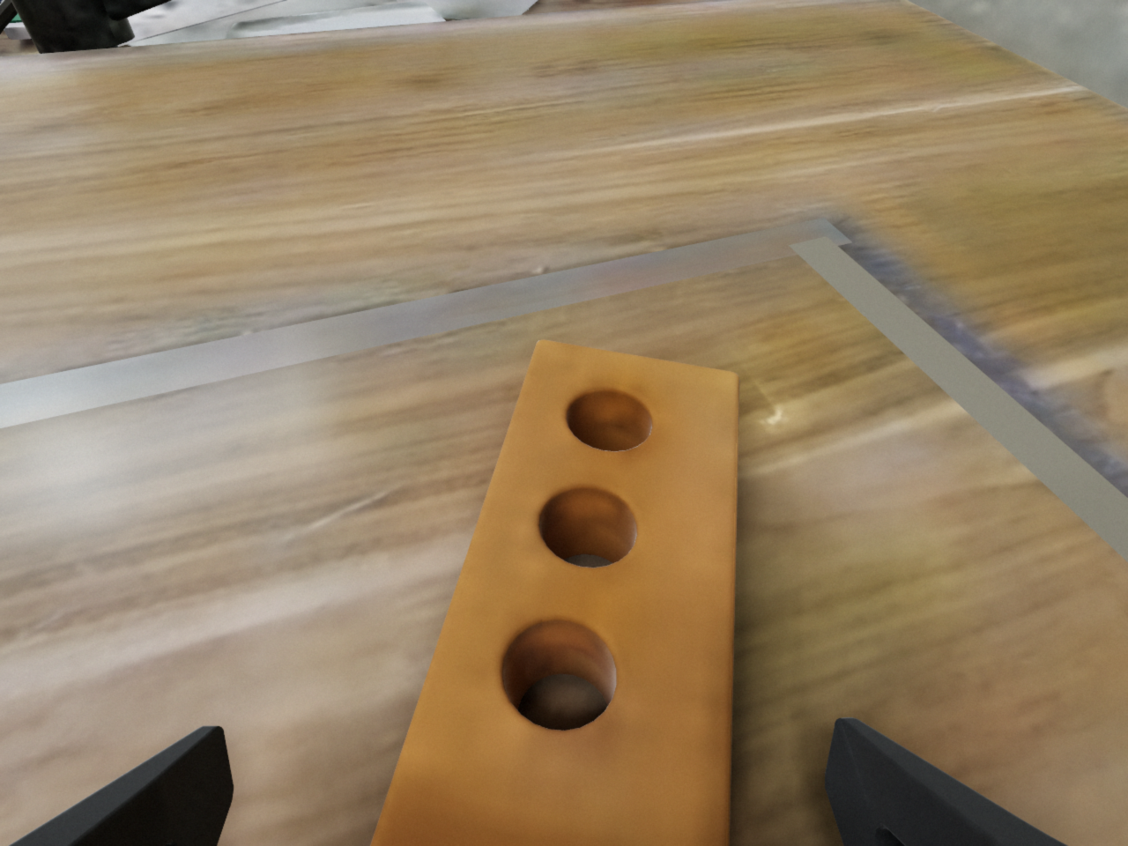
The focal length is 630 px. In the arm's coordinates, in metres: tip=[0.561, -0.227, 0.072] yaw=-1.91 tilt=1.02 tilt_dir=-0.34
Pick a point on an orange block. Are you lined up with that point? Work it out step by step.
Orange block: pixel (634, 456)
Spot straight below the gripper: (534, 786)
Gap right in the image ≈ 0.021 m
Gap up in the image ≈ 0.055 m
Image right, in the arm's axes = (cos(yaw), sin(yaw)) = (cos(-1.91), sin(-1.91)) = (-0.333, -0.943)
Image up, in the arm's axes = (-sin(yaw), cos(yaw)) = (0.943, -0.333)
Move = gap right × image right + gap up × image up = 0.021 × (-0.333, -0.943) + 0.055 × (0.943, -0.333) = (0.045, -0.038) m
Target = tip + move = (0.561, -0.227) + (0.045, -0.038) = (0.606, -0.265) m
Length of the move = √(0.045² + (-0.038)²) = 0.059 m
Lined up (within 0.02 m)? 0.059 ≥ 0.02, so no
